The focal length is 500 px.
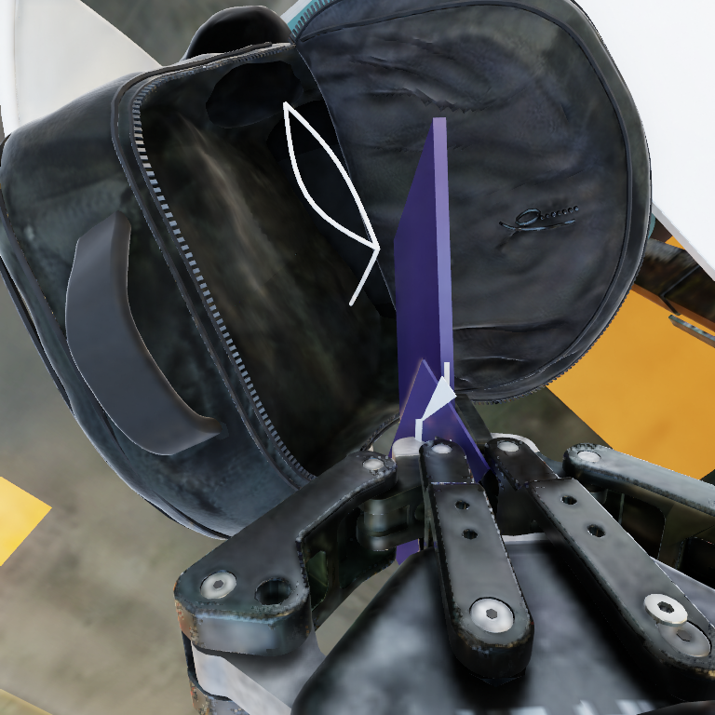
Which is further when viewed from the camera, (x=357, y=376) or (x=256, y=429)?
(x=357, y=376)

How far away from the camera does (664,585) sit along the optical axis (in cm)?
7.7

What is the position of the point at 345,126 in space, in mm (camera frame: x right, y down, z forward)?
(-8, -160, 342)

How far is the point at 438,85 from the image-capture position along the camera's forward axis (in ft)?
1.01

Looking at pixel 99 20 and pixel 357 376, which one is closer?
pixel 99 20

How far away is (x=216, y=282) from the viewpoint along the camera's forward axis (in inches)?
13.43

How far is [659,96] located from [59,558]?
5.765 ft

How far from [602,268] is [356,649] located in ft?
1.11

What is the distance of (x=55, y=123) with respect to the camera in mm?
215

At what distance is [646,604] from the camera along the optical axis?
0.07m

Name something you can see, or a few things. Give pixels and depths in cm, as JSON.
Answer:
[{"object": "thin purple notebook", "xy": [432, 247], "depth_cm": 16.4}]

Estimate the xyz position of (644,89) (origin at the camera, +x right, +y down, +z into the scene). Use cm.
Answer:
(19.7, -18.3, 33.9)

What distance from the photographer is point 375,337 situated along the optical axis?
614mm

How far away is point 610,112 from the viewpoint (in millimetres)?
303

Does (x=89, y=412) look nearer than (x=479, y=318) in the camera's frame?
Yes

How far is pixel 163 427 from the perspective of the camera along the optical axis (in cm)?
22.3

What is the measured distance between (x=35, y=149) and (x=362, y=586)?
4.950 ft

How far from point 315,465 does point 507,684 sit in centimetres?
34.9
